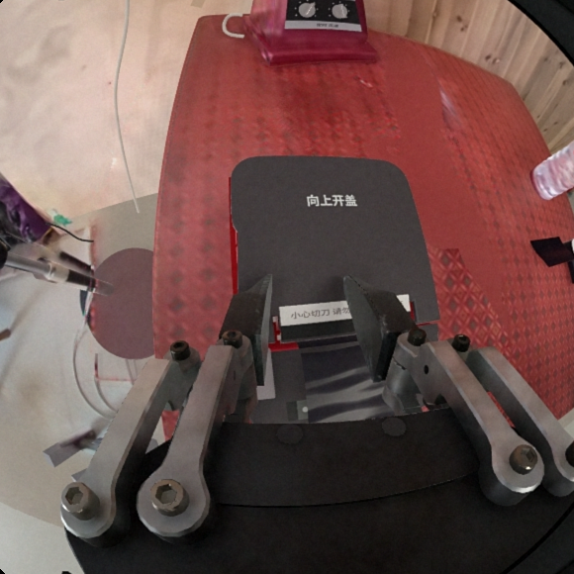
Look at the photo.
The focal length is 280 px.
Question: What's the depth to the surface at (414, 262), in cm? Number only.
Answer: 15.0

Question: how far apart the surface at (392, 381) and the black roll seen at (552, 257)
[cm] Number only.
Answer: 41.6

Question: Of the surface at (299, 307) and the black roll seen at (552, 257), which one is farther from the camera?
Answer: black roll seen at (552, 257)

